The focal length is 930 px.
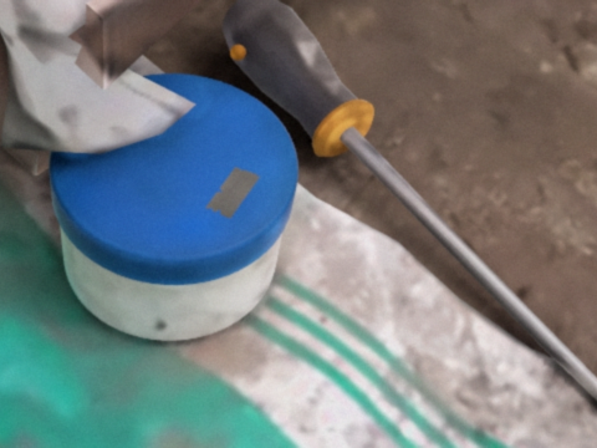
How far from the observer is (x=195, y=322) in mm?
382

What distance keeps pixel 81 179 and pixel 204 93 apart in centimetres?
6.8

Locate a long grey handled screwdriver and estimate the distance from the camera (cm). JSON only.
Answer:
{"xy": [254, 25], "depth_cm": 47.0}

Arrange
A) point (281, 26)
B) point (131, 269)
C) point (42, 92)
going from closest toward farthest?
point (42, 92), point (131, 269), point (281, 26)

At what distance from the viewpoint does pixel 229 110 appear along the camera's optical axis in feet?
1.28

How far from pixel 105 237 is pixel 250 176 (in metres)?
0.06

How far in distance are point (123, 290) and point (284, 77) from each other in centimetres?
14.9

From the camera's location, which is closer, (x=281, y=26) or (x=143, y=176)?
(x=143, y=176)

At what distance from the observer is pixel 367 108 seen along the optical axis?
45.0cm

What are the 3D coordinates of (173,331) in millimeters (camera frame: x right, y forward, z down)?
(-51, 383, 44)

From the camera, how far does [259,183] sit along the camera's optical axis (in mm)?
368

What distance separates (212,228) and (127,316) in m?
0.06

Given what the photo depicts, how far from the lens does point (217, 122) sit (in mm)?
385

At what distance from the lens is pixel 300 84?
456 mm

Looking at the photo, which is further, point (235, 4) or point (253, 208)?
point (235, 4)

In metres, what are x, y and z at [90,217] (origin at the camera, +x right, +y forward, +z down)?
(-0.076, 0.347, -0.003)

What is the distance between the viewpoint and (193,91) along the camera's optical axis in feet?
1.29

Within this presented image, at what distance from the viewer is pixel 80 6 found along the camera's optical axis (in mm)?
274
